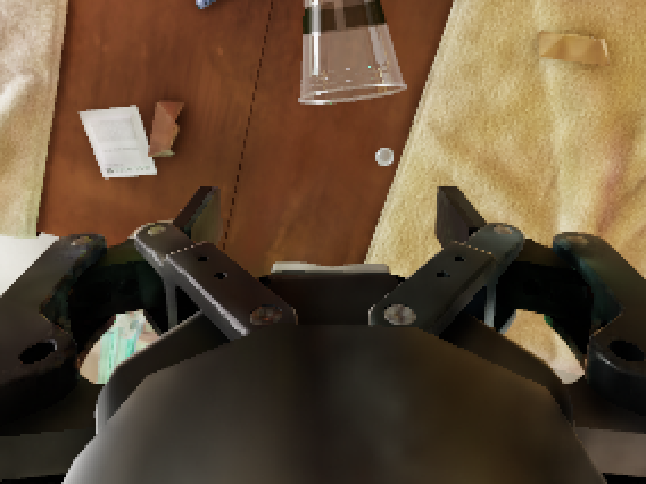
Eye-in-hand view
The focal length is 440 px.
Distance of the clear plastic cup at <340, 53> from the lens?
about 323 mm

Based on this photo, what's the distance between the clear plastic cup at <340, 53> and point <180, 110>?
about 203 mm

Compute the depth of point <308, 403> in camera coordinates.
about 48 mm

